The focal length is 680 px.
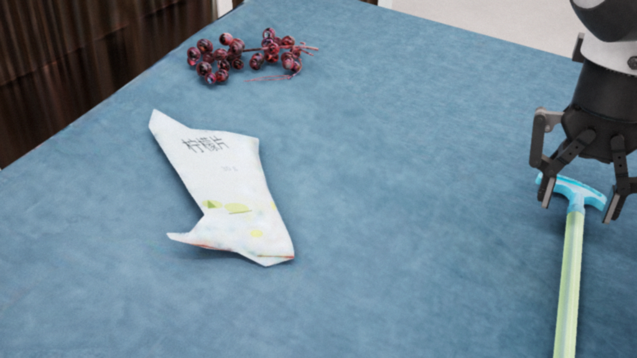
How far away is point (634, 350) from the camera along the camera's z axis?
2.091 feet

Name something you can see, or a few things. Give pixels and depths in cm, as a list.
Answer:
- white snack bag [208,169]: 76.0 cm

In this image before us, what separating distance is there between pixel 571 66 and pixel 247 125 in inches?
19.82

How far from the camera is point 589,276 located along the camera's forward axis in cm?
70.5

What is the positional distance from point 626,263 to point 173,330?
1.541ft

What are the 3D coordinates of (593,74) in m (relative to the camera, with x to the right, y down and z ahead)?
(0.258, -0.098, 0.642)

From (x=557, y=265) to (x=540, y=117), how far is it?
15.6 centimetres

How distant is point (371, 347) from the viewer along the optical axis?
0.626 metres

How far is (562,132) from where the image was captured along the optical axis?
89.7 centimetres

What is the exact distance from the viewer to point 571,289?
0.662 m

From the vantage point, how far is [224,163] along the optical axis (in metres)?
0.768

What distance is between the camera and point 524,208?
2.559ft

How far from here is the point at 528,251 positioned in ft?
2.390

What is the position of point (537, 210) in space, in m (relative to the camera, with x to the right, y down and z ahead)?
(0.249, 0.036, 0.779)

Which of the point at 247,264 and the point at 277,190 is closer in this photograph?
the point at 247,264

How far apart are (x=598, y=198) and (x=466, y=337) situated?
0.261 meters

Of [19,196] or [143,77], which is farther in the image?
[143,77]

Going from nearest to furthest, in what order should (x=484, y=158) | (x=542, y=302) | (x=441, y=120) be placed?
(x=542, y=302)
(x=484, y=158)
(x=441, y=120)
